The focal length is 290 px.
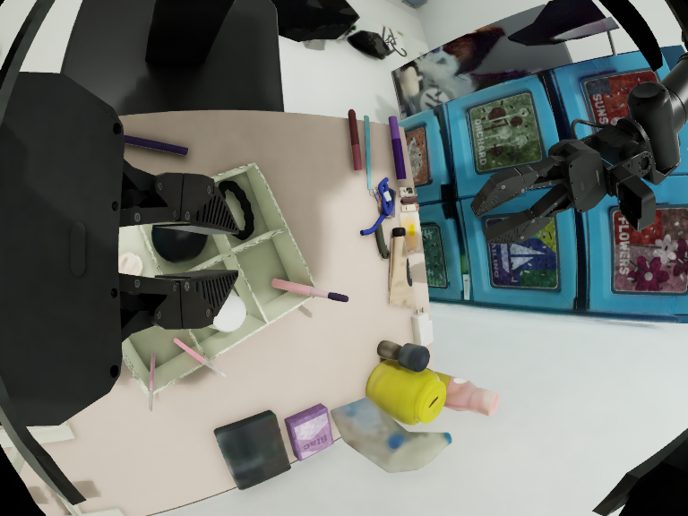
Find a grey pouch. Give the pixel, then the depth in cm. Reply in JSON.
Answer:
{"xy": [399, 450], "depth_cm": 34.2}

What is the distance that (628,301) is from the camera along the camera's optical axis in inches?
20.28

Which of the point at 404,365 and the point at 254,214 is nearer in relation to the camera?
the point at 254,214

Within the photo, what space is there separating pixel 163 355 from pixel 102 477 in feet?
0.685

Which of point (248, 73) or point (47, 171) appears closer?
point (47, 171)

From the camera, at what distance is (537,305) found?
75.1 centimetres

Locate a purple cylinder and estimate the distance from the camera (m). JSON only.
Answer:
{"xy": [399, 154], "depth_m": 0.495}

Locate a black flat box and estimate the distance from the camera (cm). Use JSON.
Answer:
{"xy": [245, 461], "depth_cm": 31.6}

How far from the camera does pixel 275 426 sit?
1.136 ft

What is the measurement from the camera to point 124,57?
1.364ft

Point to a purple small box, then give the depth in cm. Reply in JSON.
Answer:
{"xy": [313, 422], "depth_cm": 37.8}

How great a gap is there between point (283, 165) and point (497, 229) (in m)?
0.300

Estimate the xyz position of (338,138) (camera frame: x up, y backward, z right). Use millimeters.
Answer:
(187, -433, -9)

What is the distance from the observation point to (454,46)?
107.4cm

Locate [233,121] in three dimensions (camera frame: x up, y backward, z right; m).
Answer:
(0.175, -0.331, -0.142)

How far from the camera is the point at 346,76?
1208 mm

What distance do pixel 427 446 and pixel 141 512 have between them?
419mm

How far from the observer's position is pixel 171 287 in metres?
0.116

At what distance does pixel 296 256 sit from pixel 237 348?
0.137 m

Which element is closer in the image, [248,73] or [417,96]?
[248,73]

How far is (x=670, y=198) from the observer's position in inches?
14.77

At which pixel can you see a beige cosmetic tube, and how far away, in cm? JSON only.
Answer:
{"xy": [396, 296], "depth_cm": 49.7}
